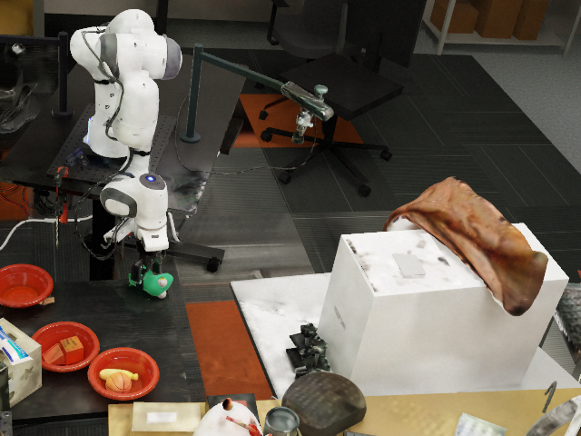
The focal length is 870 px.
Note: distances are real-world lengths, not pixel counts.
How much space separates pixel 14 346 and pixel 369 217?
2521 millimetres

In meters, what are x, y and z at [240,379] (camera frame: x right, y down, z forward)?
(-0.191, 0.610, 3.296)

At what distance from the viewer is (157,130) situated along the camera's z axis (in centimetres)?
286.6

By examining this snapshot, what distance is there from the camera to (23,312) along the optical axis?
2.371 m

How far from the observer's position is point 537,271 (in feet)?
7.069

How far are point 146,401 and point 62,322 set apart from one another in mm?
321

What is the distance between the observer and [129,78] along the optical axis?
2.137m

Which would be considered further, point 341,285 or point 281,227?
point 281,227

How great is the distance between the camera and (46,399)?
84.15 inches

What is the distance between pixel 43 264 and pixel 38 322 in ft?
4.485

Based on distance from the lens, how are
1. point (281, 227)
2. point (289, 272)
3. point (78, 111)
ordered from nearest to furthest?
point (78, 111)
point (289, 272)
point (281, 227)

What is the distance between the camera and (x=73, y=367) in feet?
7.106

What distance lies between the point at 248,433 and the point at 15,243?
219.6 centimetres

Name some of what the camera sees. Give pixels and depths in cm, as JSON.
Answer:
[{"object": "brown cloth", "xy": [521, 267], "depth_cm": 217.4}, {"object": "green toy", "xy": [152, 287], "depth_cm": 246.2}, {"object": "red bowl", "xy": [15, 293], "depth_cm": 242.3}]

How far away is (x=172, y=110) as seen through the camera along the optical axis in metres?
3.012

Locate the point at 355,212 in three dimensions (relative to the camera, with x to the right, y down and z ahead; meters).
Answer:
(0.323, -0.029, 4.332)

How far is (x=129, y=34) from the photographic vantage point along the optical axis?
216.2cm

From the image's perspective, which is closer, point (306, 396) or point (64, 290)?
point (306, 396)
